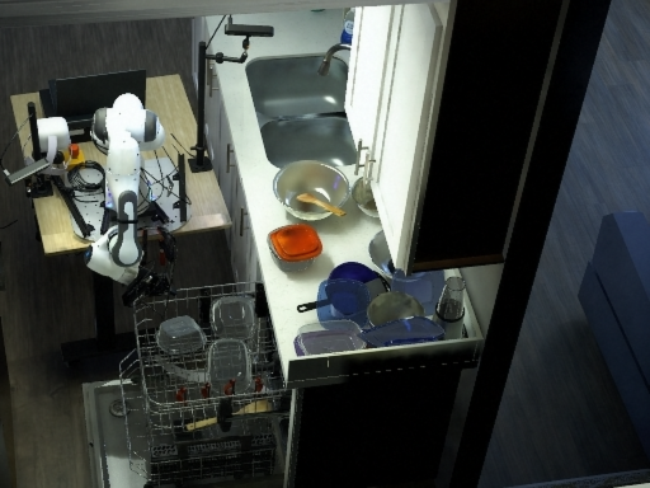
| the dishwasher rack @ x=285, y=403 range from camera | 4.56 metres |
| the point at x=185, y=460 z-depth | 4.71 metres |
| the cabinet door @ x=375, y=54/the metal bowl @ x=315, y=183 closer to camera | The cabinet door |
